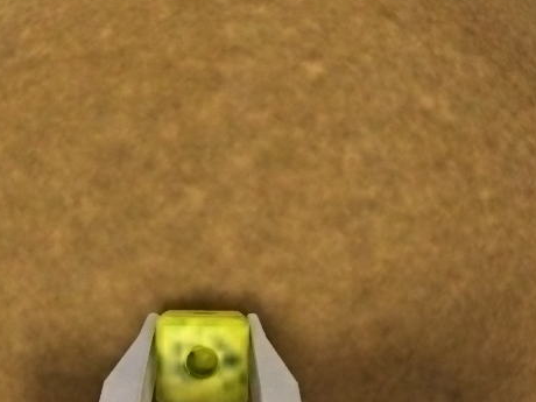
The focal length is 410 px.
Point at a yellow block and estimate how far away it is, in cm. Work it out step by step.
Position in the image: (219, 353)
Edge pixels: (156, 358), (249, 358)
Span in the image = 249 - 156 = 93 px
Actual span ≈ 3.4 cm
Depth = focal length × actual span / span in the image = 410 × 3.4 / 93 = 15.0 cm
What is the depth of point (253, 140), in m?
0.188
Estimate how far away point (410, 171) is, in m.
0.187
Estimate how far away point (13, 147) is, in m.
0.187
